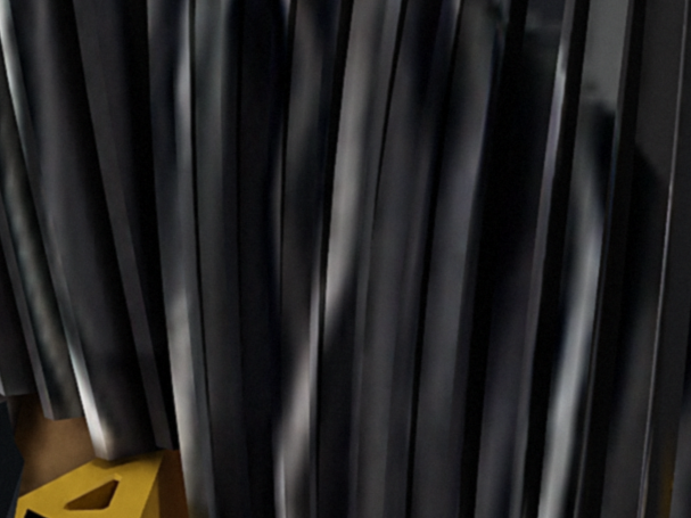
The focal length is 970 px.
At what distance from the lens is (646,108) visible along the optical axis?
9.1cm

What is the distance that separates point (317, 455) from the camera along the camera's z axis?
9.7 cm

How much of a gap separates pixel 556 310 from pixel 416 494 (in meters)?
0.02

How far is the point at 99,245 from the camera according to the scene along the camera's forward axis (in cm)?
10.6

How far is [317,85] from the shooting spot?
0.304ft

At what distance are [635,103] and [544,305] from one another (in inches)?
0.92

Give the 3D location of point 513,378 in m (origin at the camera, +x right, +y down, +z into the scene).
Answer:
(0.016, 0.012, 0.094)

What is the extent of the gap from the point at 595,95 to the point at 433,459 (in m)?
0.04

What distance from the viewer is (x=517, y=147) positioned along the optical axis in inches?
3.62

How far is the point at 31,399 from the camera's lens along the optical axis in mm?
138

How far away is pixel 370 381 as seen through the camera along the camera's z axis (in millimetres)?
94

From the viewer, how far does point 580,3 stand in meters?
0.09

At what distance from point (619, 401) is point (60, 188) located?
0.201 ft

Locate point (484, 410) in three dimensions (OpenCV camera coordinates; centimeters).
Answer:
(1.4, 1.5, 9.5)

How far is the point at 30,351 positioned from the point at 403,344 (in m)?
0.04

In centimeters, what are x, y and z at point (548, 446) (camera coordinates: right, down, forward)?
(2.0, 1.9, 9.6)

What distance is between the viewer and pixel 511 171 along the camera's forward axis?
0.303ft

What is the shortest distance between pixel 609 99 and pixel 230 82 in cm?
3.7
